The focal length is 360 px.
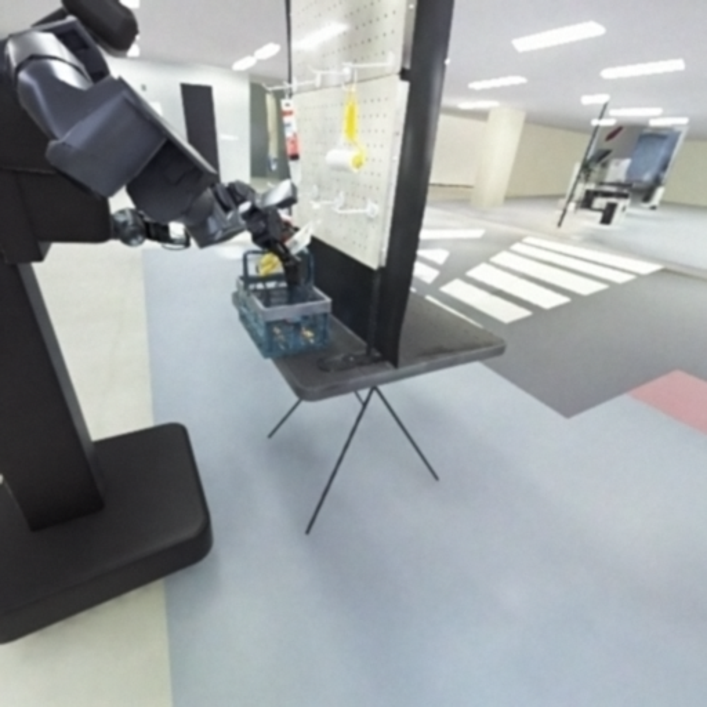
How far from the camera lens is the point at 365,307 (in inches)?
43.64

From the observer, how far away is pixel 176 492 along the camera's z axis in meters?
1.193

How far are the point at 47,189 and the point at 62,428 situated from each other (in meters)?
0.591

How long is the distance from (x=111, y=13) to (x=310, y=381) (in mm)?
808

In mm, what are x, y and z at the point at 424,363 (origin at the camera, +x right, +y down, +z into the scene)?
(208, 30, 1054)

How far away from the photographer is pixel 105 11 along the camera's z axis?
2.131ft

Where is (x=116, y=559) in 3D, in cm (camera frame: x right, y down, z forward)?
(-64.8, 56.5, 98.8)

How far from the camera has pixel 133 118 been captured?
1.266 ft

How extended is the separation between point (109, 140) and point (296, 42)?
0.980 metres

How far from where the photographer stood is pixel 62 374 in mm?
946

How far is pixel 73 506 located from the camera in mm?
1060

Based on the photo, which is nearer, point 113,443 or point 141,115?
point 141,115

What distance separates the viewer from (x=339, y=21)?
86.2cm

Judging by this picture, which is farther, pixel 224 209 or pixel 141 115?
pixel 224 209

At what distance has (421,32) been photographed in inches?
27.44

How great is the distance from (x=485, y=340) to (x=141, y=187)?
106.1 centimetres

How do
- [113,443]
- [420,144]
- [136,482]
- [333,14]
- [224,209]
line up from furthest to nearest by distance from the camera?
[113,443] > [136,482] > [333,14] > [420,144] > [224,209]
